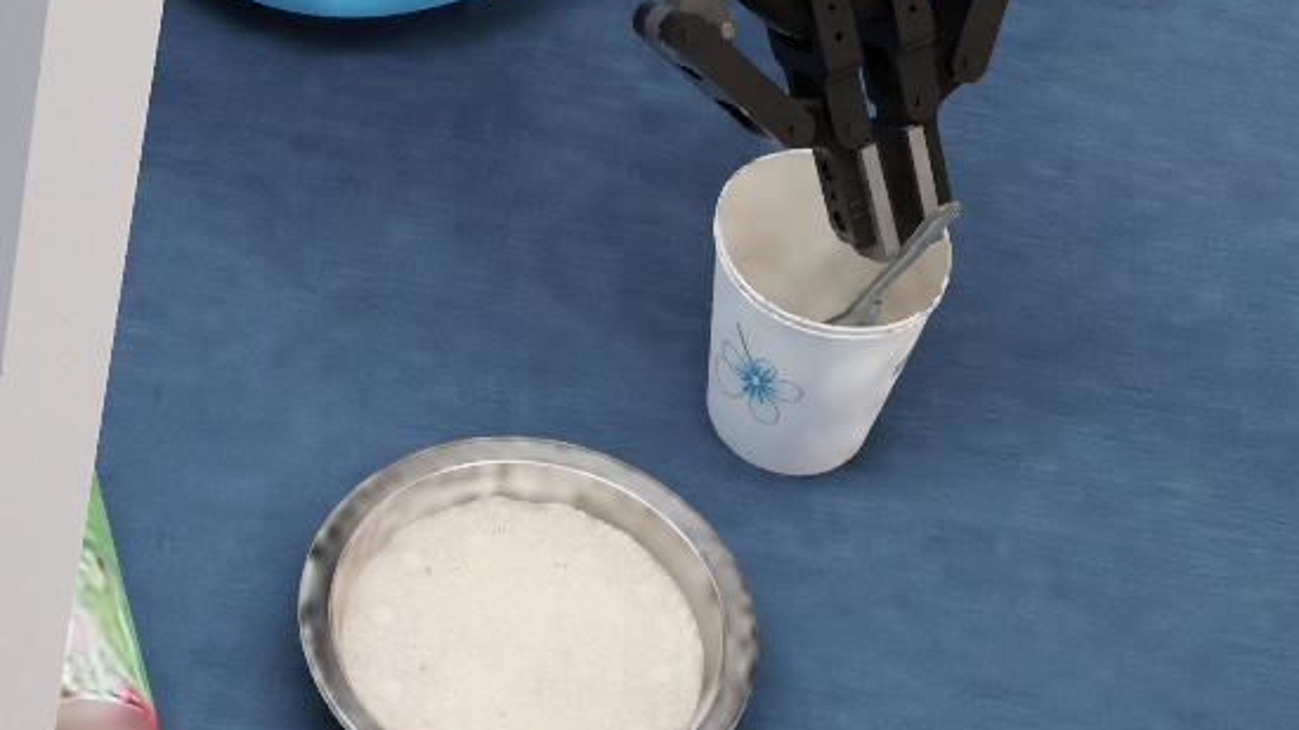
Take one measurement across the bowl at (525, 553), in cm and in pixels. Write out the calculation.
Actual span ≈ 13.5 cm
Edges: (300, 628), (755, 628)
Apparent span = 755 - 300 = 455 px
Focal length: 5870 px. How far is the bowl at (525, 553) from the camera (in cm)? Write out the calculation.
Distance from the camera = focal length * actual span / apparent span = 5870 * 13.5 / 455 = 174.2 cm
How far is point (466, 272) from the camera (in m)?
1.854
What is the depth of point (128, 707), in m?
1.660
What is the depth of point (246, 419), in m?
1.803
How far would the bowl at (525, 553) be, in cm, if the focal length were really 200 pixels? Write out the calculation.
Distance from the camera = focal length * actual span / apparent span = 200 * 13.5 / 455 = 5.9 cm
